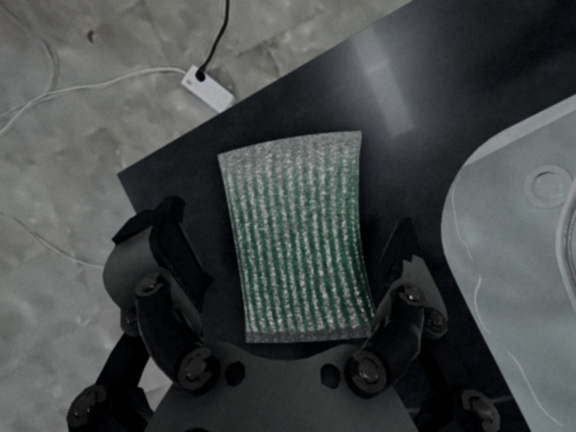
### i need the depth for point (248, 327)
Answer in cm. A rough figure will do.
14

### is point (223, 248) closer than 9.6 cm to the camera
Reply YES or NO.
NO

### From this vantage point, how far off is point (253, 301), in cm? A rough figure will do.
13

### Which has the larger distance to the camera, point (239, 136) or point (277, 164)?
point (239, 136)

